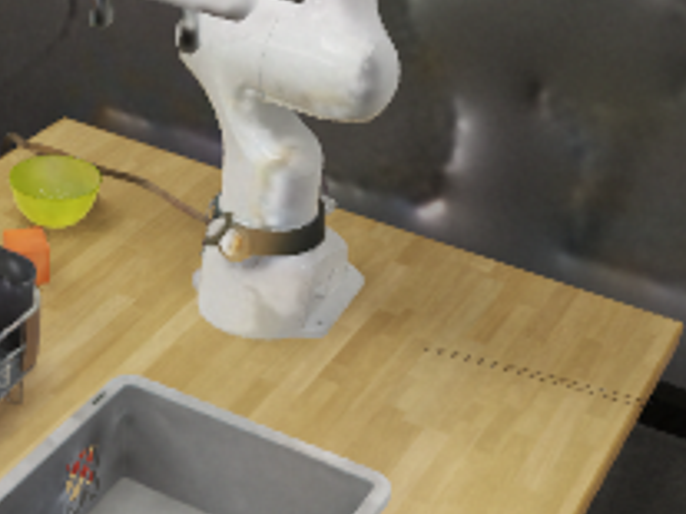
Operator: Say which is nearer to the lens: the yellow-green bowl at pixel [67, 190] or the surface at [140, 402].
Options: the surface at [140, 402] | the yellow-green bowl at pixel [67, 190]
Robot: the surface at [140, 402]
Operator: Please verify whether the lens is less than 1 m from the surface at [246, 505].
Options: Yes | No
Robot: No
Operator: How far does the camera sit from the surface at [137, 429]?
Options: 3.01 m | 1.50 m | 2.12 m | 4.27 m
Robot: 1.50 m
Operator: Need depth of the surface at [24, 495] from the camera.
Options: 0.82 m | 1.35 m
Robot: 1.35 m
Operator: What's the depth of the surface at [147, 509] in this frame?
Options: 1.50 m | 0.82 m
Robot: 1.50 m
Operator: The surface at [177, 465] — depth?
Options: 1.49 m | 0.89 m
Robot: 1.49 m
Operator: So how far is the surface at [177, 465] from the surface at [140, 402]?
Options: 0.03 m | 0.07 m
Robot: 0.07 m
